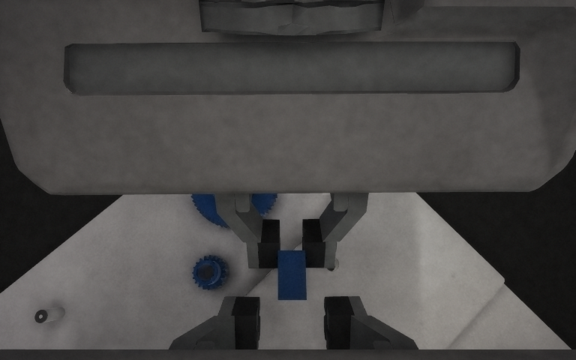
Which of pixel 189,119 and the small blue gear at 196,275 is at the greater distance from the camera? the small blue gear at 196,275
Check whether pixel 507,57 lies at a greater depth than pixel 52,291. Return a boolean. false
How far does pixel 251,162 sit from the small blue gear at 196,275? 0.122m
